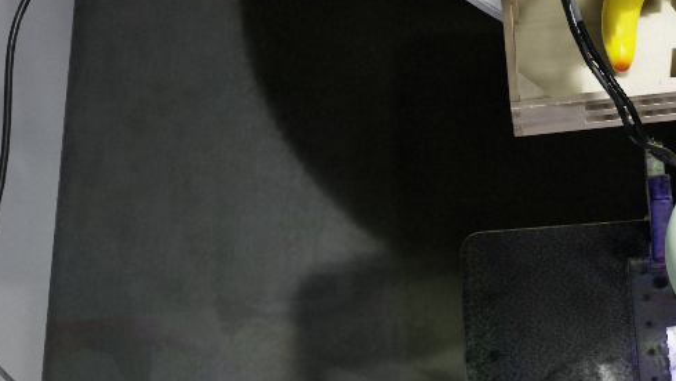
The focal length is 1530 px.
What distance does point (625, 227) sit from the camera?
1363 mm

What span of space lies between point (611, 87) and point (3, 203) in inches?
48.83

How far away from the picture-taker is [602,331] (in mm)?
1321

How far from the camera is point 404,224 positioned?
2.253 m

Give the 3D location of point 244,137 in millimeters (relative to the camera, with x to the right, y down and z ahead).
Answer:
(-143, -82, 2372)

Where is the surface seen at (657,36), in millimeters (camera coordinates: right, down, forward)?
(306, -148, 1462)

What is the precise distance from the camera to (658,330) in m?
1.299

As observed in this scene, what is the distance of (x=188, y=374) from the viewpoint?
2193 millimetres

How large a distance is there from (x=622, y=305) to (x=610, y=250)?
0.178ft

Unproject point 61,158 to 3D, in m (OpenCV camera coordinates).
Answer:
(-0.428, -0.050, 2.403)

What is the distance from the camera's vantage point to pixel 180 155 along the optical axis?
93.50 inches

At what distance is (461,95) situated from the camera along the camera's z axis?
7.693 ft

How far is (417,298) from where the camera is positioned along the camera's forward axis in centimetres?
219.2

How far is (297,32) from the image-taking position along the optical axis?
8.044ft
